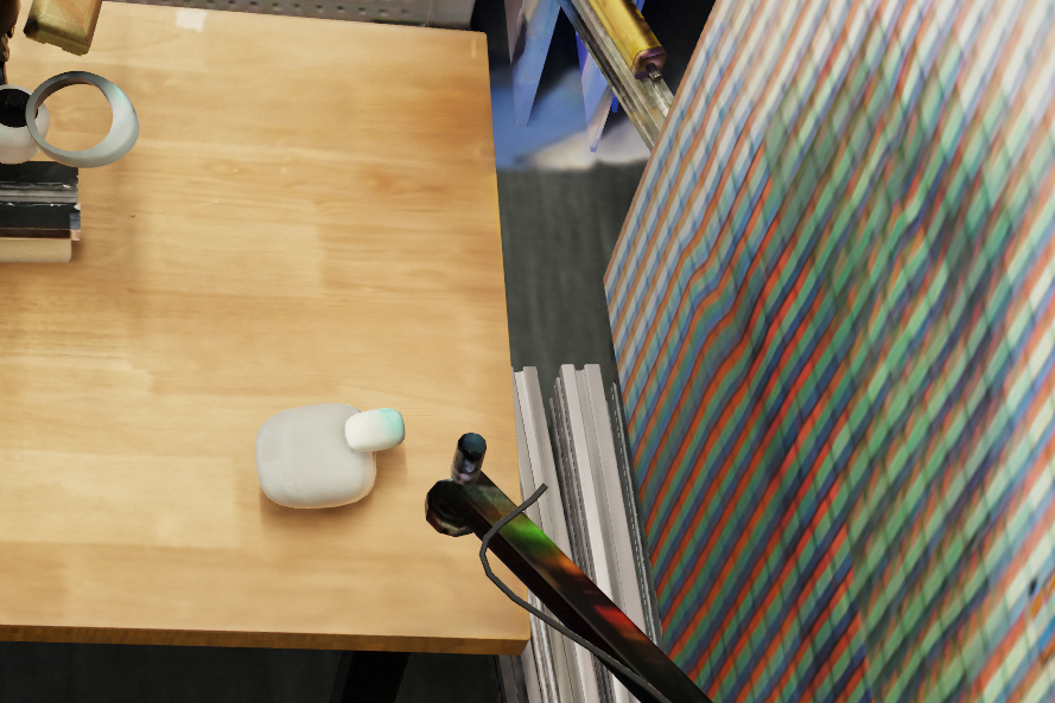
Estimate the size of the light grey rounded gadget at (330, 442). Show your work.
Real span ~ 7.5 cm
Edge pixels: (330, 403), (330, 507)
Span in the image = 507 - 403 = 104 px
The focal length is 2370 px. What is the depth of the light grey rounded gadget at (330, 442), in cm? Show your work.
Depth = focal length * real span / span in the image = 2370 * 7.5 / 104 = 170.9 cm
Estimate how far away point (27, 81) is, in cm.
194.8
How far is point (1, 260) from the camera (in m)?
1.83
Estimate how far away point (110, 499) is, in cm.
172.6
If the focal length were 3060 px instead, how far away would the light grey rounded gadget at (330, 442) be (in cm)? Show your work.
Depth = focal length * real span / span in the image = 3060 * 7.5 / 104 = 220.7 cm
